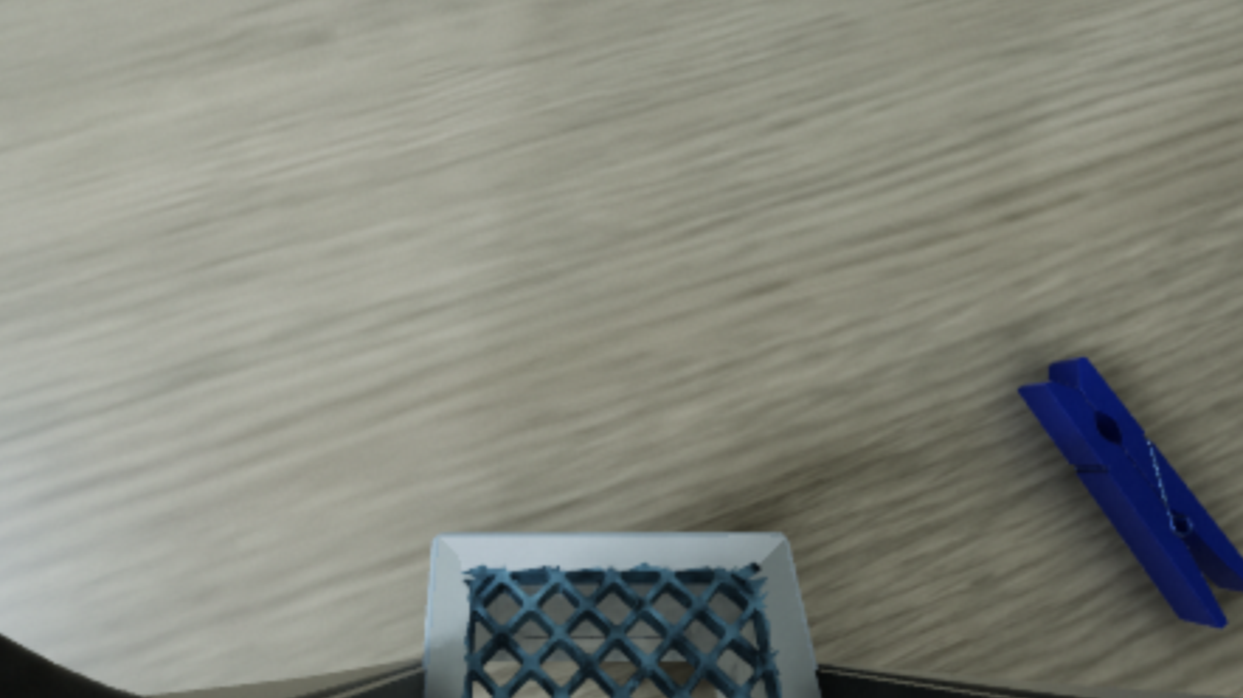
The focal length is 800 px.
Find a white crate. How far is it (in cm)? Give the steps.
Pixel: (681, 586)
Edge pixels: (424, 696), (821, 696)
Size in the image = 821 - 424 = 397 px
True size ≈ 3.8 cm
Depth = focal length * true size / size in the image = 800 * 3.8 / 397 = 7.7 cm
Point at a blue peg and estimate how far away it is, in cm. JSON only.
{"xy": [1140, 474], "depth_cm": 12.9}
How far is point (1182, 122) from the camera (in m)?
0.152
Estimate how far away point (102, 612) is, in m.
0.127
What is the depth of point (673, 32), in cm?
15.1
